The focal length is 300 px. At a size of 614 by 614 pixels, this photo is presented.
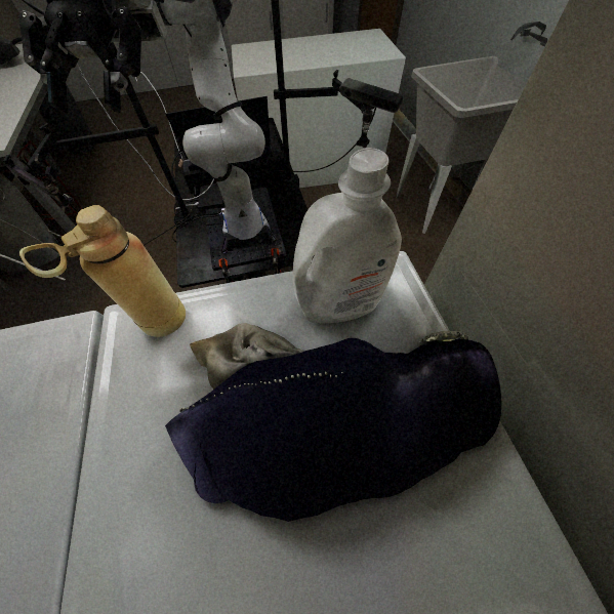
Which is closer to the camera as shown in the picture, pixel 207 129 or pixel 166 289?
pixel 166 289

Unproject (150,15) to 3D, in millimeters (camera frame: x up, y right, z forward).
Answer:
(412, -225, 453)

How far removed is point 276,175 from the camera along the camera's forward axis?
152.4cm

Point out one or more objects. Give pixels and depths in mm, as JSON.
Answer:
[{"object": "navy blue cloth", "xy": [301, 442], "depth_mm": 333}, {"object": "beige cloth", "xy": [251, 341], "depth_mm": 543}, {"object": "white laundry detergent jug", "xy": [358, 269], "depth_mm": 476}, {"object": "yellow water bottle", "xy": [162, 316], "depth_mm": 537}]

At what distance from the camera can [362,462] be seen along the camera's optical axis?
35.5 cm

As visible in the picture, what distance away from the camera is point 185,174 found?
4.607ft

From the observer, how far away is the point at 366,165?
0.39 meters

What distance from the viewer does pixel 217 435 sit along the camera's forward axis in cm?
38.3

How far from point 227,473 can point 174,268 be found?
2.12 m

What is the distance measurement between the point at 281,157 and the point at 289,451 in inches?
56.43

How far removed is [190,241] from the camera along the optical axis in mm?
1295

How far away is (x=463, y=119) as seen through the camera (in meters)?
1.74

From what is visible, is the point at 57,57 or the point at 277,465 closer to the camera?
the point at 277,465

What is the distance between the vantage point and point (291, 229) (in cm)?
132.3

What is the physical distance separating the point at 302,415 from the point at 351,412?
0.06m

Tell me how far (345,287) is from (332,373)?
0.18 meters

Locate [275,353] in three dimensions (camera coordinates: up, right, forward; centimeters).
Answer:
(-8.7, -5.5, 51.1)

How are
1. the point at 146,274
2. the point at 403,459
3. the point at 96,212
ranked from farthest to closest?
the point at 146,274 → the point at 96,212 → the point at 403,459
